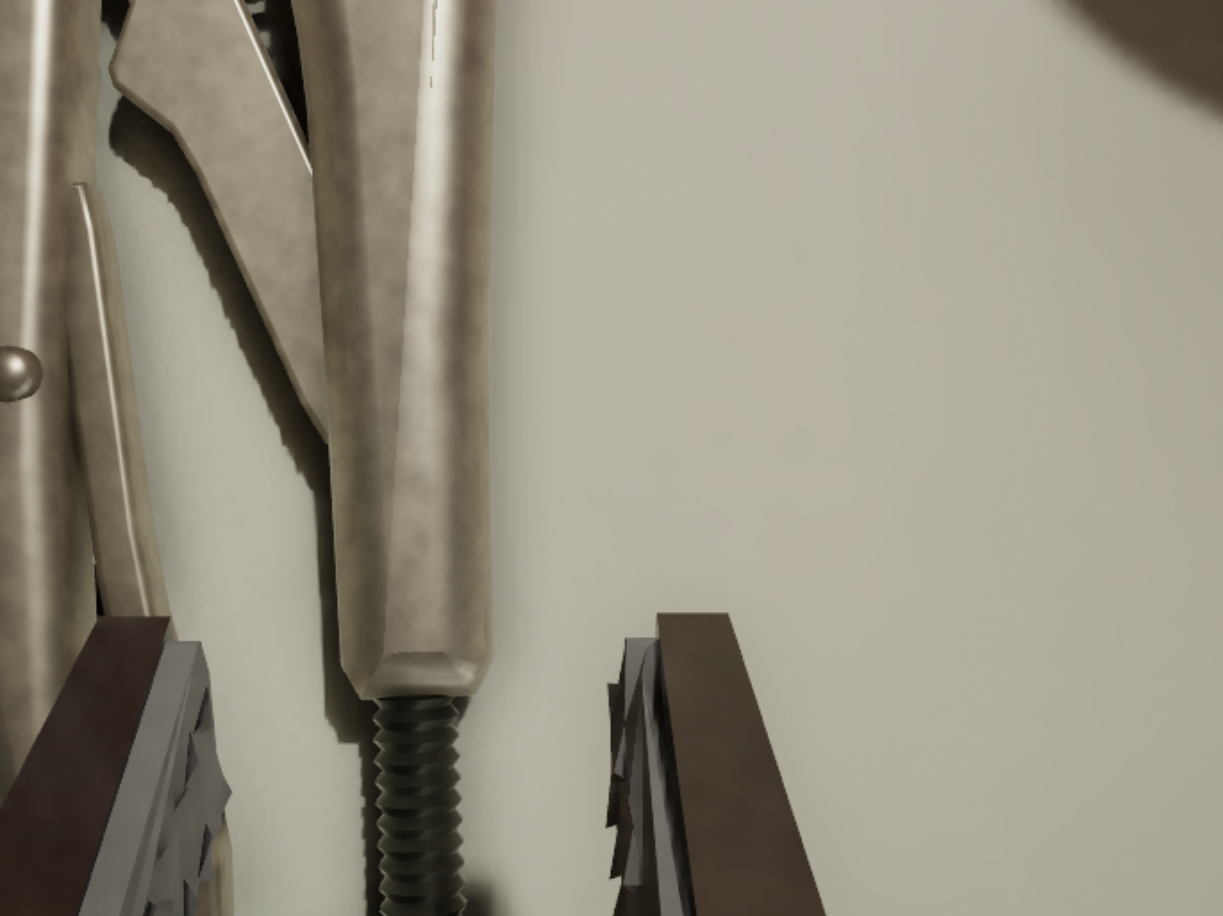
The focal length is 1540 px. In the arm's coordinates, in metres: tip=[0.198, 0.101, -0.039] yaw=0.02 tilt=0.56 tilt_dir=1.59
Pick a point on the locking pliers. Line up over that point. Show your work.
Locking pliers: at (331, 281)
Going straight down, the gripper lands at: (444, 655)
Offset right in the picture: about -0.010 m
Offset up in the picture: about 0.034 m
Picture right, in the arm's axes = (cos(yaw), sin(yaw)) = (cos(0.02), sin(0.02)) = (1.000, 0.020)
Picture up, in the arm's axes = (-sin(yaw), cos(yaw)) = (-0.020, 1.000)
Move = offset right * picture right + offset up * picture up = -0.010 * (1.000, 0.020) + 0.034 * (-0.020, 1.000) = (-0.011, 0.034) m
Target = tip + move = (0.198, 0.101) + (-0.011, 0.034) = (0.187, 0.135) m
Distance to move = sqrt((-0.011)^2 + 0.034^2) = 0.036 m
Lined up before moving (within 0.02 m)? 0.036 >= 0.02, so no
